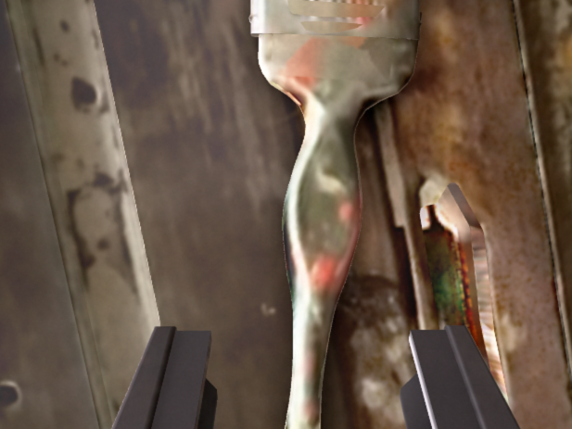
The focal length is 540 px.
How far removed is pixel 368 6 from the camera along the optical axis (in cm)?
15.9

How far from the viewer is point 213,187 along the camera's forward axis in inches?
7.01

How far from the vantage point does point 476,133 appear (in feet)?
0.58

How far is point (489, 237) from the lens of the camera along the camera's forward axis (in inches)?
7.06

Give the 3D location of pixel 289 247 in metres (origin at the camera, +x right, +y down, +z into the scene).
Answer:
(0.001, 0.010, 0.168)

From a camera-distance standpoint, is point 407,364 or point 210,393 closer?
point 210,393

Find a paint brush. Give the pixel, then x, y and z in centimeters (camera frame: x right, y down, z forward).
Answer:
(348, 62), at (1.9, -4.5, 16.0)

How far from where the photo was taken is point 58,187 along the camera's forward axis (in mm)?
184

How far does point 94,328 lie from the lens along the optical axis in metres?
0.19

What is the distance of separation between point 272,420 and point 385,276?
0.206 ft

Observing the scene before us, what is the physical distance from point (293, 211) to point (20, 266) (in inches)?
3.71

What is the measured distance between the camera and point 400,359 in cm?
18.3

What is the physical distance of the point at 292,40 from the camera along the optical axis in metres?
0.16

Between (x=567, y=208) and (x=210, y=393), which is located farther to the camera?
(x=567, y=208)

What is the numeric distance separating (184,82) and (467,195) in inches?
3.96

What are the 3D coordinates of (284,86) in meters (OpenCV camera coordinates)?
(-0.001, -0.039, 0.163)

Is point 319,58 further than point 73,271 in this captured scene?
No

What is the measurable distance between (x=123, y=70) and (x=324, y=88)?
0.07 metres
